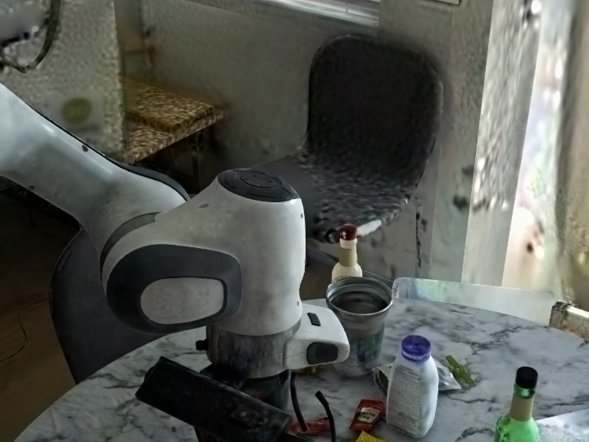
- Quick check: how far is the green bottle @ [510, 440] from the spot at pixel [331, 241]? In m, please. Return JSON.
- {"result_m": 1.20}
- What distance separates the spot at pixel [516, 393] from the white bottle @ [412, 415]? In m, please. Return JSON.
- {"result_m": 0.18}
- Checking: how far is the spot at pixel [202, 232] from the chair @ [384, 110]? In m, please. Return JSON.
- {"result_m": 1.77}
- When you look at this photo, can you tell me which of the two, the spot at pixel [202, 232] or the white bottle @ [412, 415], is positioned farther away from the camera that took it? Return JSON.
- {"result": "white bottle @ [412, 415]"}
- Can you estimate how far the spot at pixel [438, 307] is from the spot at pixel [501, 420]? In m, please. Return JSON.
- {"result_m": 0.39}
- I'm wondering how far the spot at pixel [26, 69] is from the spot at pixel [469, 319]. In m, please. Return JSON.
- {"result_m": 1.42}
